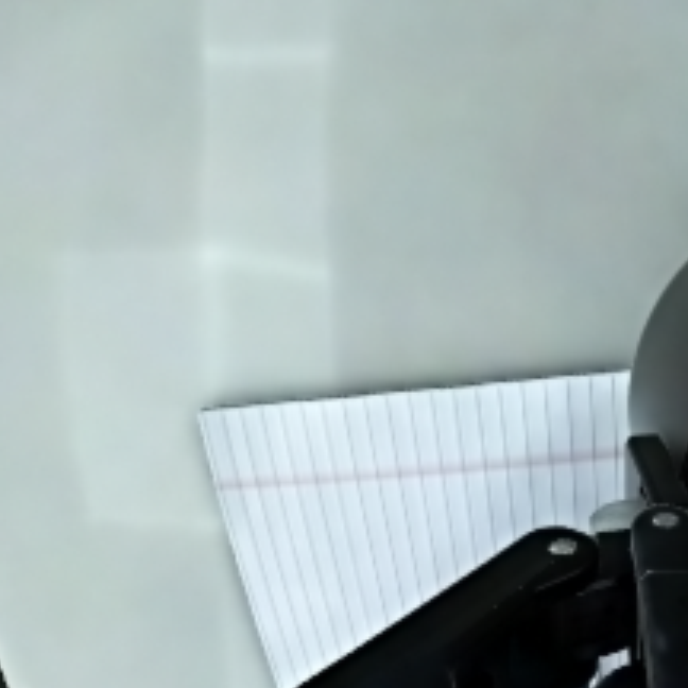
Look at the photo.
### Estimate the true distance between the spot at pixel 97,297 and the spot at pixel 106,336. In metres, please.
The estimated distance from the spot at pixel 106,336 to the spot at pixel 97,297 is 0.017m.

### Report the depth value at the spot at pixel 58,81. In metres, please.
The estimated depth of the spot at pixel 58,81 from the camera is 0.288m.

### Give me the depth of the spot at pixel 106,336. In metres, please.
In camera coordinates, the spot at pixel 106,336 has a depth of 0.314m.

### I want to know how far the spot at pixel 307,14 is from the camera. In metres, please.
The depth at the spot at pixel 307,14 is 0.262m.

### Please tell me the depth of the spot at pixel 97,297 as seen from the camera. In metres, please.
The spot at pixel 97,297 appears at a camera distance of 0.310m.

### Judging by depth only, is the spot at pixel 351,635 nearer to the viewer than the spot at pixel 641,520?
no

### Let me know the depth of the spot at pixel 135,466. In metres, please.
The spot at pixel 135,466 appears at a camera distance of 0.328m.

